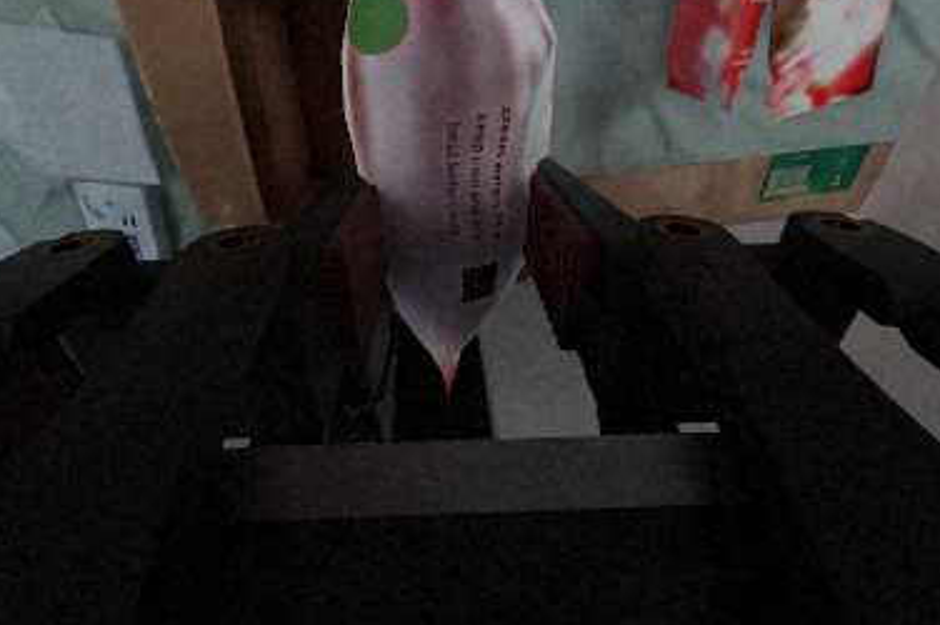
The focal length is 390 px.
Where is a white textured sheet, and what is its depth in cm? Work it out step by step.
Pixel: (68, 68)
Opposite edges: (20, 117), (129, 83)
Span in pixels = sqrt((129 - 20)^2 + (117 - 83)^2) = 114 px
Physical span ≈ 10.9 cm
Distance = focal length * physical span / span in pixels = 390 * 10.9 / 114 = 37.3 cm
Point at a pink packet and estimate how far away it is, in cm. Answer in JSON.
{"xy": [458, 193], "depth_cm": 8.5}
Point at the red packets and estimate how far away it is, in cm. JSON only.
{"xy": [738, 3], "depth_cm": 29.4}
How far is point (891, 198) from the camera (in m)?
1.103
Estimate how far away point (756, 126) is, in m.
0.440
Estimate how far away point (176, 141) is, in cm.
28.0
